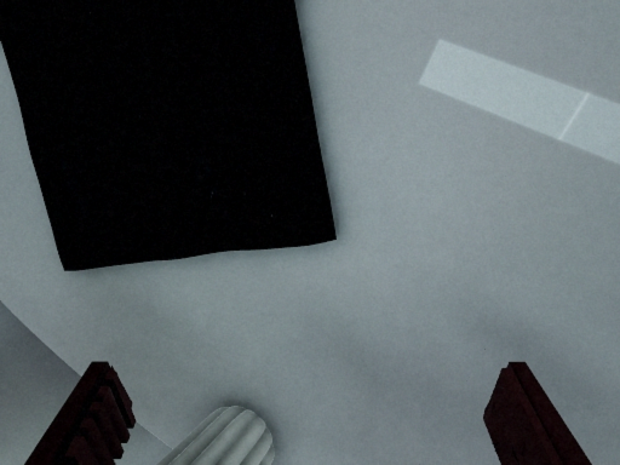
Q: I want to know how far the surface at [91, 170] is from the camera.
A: 28.9 centimeters
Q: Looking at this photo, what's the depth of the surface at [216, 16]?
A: 22.2 centimeters
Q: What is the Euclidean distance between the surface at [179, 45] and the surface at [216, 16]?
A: 3.0 centimeters
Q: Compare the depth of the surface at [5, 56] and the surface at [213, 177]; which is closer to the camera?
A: the surface at [213, 177]
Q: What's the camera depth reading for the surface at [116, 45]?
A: 25.5 centimeters
